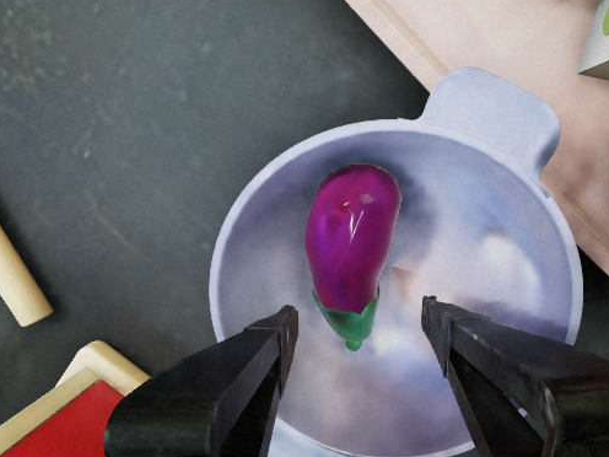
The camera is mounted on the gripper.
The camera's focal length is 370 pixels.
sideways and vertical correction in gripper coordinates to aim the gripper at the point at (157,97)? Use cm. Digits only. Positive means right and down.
(-8.9, -7.5)
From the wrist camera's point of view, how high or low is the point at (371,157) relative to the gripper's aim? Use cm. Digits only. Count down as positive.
-5.6
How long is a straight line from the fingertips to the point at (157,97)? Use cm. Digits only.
13.2
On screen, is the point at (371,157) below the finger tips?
no
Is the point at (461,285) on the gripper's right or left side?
right
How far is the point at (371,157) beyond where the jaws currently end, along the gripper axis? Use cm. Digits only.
2.1
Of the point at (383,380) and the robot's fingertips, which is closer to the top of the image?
the robot's fingertips
